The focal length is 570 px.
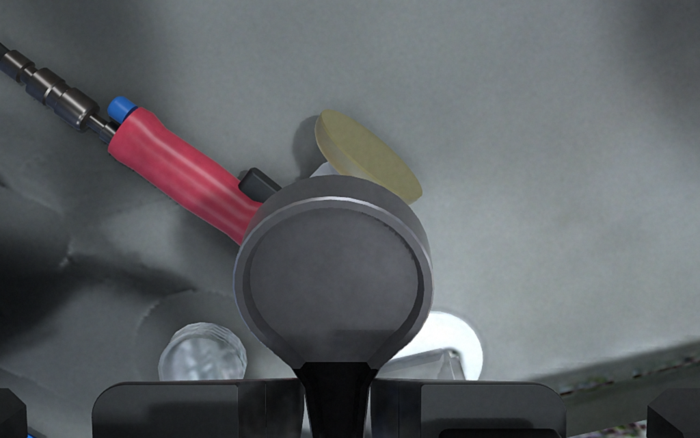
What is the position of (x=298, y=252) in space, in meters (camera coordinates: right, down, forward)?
(-0.014, 0.009, 0.153)

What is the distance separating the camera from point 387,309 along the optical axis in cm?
16.0

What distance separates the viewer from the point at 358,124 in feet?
1.114

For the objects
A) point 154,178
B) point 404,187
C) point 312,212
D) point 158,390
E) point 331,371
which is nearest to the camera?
point 158,390

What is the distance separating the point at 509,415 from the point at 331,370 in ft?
0.229

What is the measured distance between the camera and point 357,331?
0.163 m

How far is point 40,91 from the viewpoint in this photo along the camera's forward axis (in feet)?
1.045

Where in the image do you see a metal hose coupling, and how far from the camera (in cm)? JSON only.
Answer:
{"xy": [57, 89], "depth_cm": 32.0}

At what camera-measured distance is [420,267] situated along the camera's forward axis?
151 millimetres

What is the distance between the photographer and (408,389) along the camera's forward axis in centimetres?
12.2

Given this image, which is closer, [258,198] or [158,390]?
[158,390]

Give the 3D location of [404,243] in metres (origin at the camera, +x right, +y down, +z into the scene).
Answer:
(0.014, 0.007, 0.152)

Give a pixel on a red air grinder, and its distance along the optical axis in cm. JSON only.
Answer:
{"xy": [152, 160], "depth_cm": 32.1}

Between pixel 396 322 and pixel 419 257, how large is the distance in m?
0.024

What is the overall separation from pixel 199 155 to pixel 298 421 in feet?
0.655

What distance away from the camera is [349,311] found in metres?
0.161

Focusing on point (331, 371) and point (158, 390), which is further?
point (331, 371)

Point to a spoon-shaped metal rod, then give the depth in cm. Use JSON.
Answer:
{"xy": [331, 308], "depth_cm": 16.1}

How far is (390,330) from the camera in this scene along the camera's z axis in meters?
0.163

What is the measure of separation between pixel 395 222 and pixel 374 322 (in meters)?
0.033
